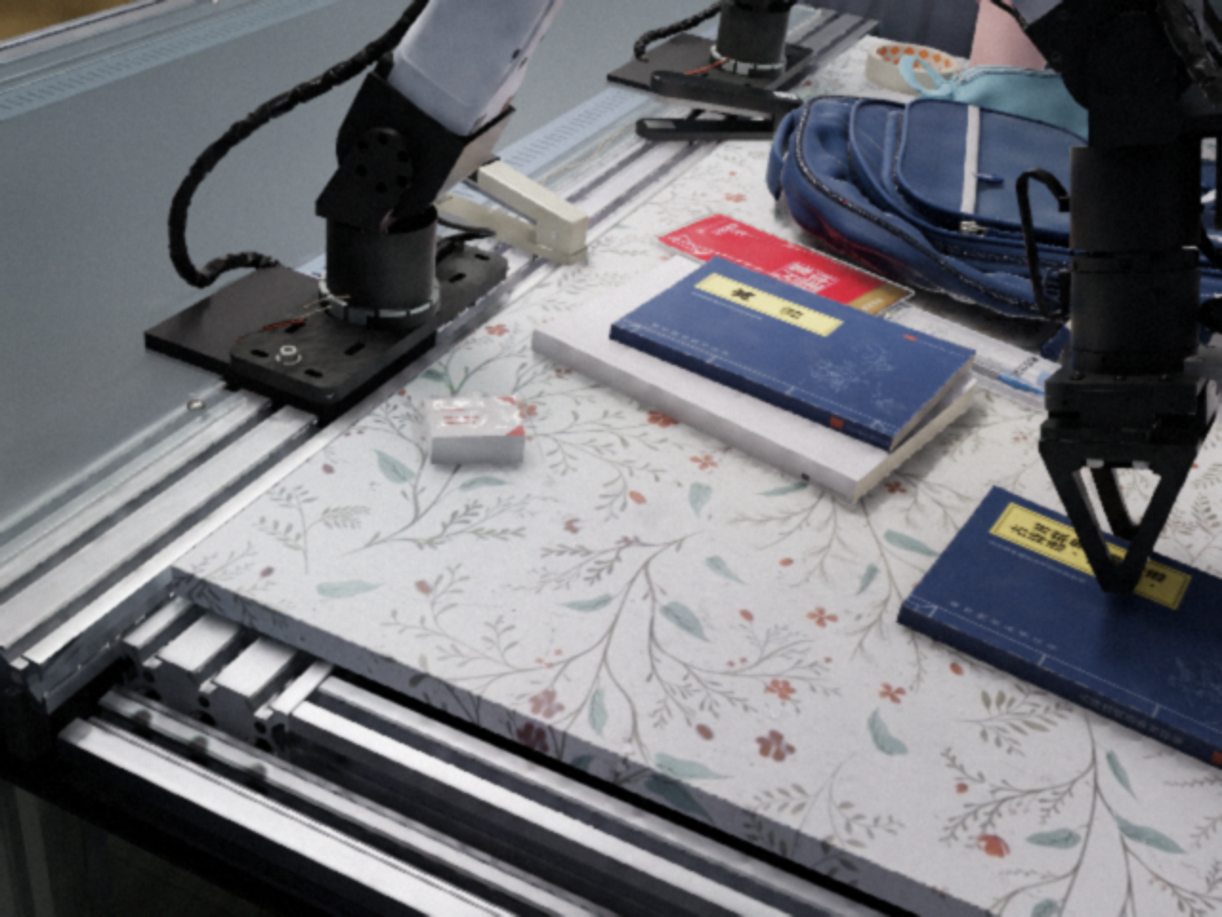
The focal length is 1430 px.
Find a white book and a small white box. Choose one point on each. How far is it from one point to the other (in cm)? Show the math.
White book: pixel (793, 447), depth ≈ 75.7 cm
Small white box: pixel (466, 446), depth ≈ 72.6 cm
Gap in the image plane ≈ 17.0 cm
Depth gap = 75.7 - 72.6 = 3.1 cm
Total distance = √(gap in the image plane² + depth gap²) = √(17.0² + 3.1²) = 17.3 cm
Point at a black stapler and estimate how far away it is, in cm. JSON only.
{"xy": [676, 128], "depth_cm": 117.4}
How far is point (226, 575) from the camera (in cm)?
63.9
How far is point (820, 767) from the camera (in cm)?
58.1
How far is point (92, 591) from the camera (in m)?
0.640
